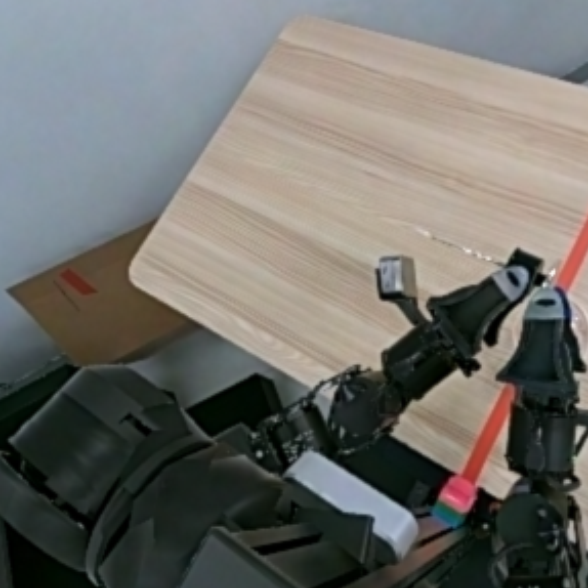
From where the picture was taken, the point at column 203, row 521 is about 10.9 inches away.
Seen from the camera, the point at column 564, row 228 lies at a depth of 29.3 inches.
The estimated depth of the point at column 507, row 60 from the camera is 54.0 inches.
